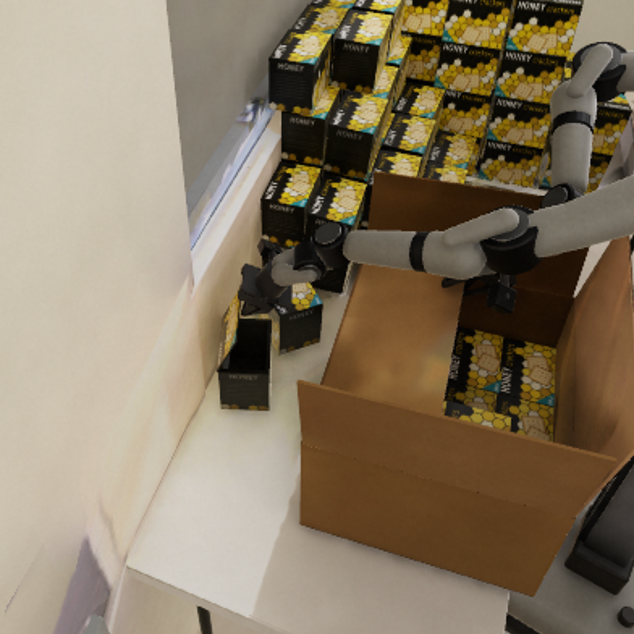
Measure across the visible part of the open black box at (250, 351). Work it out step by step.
Real size: about 11.0 cm
Opposite edges: (218, 351), (271, 351)
Size in pixels = 271 - 218 = 53 px
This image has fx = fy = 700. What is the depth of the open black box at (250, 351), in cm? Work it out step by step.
Depth = focal length * real size / size in pixels = 700 * 11.0 / 53 = 145.3 cm
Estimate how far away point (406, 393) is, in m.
1.115
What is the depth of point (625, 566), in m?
1.670
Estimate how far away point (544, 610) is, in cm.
169.5
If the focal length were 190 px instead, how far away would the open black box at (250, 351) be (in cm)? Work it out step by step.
Depth = focal length * real size / size in pixels = 190 * 11.0 / 53 = 39.4 cm
